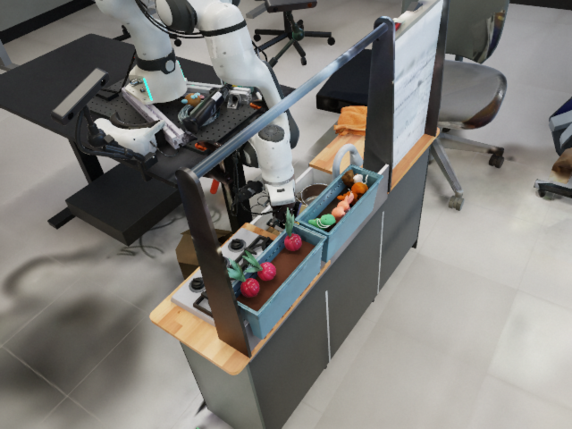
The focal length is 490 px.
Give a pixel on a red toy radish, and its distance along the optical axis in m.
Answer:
(290, 241), 1.123 m

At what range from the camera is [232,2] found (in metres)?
1.21

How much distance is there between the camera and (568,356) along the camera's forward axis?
5.409 ft

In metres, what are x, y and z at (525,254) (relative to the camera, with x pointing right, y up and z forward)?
(0.978, -0.163, 1.991)

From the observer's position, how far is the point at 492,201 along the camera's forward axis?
7.340 ft

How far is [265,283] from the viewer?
1.08 metres

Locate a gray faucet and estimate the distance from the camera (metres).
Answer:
(353, 155), 1.346 metres

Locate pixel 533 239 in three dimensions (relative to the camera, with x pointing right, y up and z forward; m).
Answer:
(1.040, -0.103, 2.048)

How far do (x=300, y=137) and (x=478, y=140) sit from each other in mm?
958

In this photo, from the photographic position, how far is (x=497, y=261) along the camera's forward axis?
197.6 cm

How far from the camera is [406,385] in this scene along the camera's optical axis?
1.62 m

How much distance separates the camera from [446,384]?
1612 millimetres

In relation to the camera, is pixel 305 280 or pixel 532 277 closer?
pixel 305 280

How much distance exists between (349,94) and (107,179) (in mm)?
1446

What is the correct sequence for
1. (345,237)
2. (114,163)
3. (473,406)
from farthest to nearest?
(114,163) > (473,406) > (345,237)

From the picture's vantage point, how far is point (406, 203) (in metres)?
1.72

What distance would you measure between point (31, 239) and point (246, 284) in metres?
1.71

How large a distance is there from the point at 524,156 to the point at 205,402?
1.93 meters

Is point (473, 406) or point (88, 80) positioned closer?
point (88, 80)
